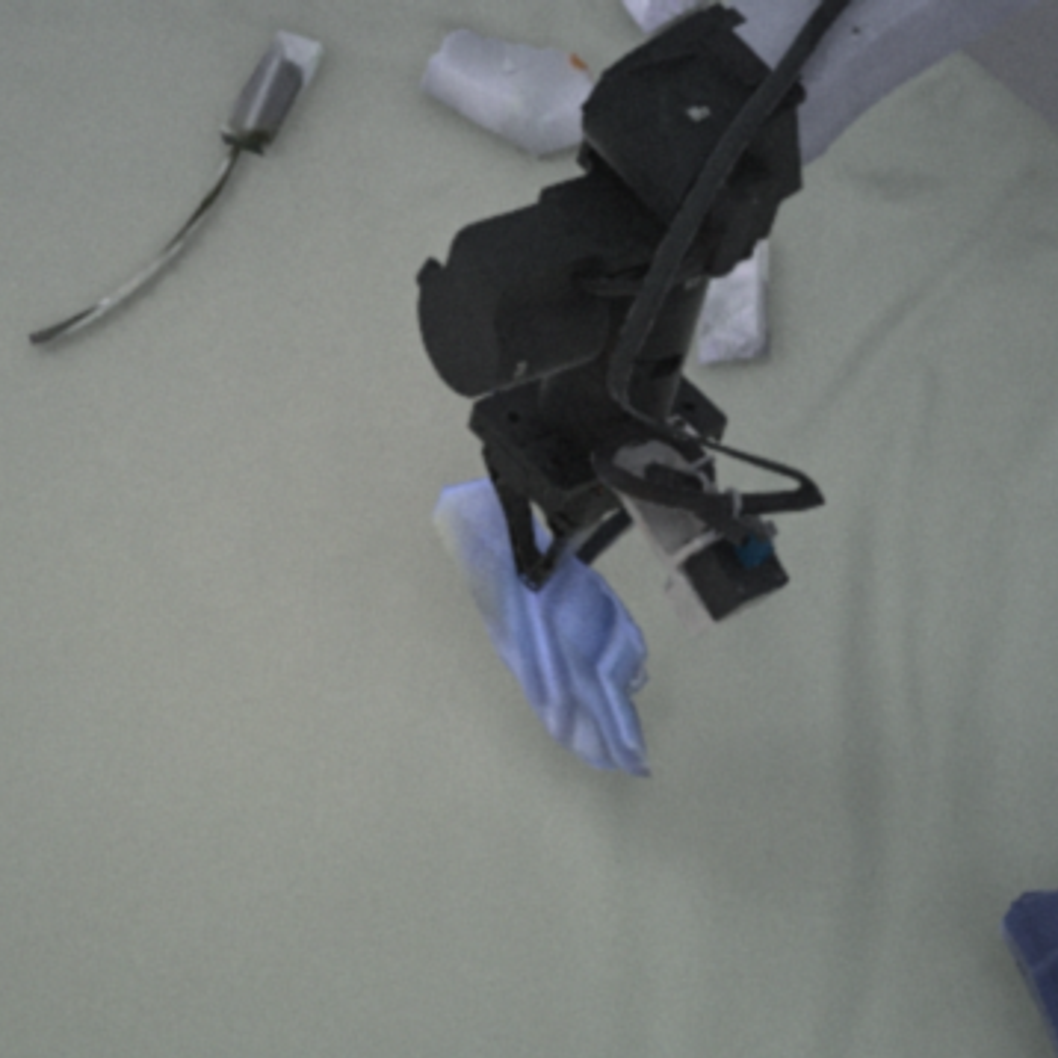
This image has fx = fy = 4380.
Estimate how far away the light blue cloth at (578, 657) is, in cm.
201.0
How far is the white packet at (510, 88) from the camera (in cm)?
237.6
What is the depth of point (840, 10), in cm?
179.9
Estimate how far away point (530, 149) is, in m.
2.28
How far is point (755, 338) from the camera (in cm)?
219.1
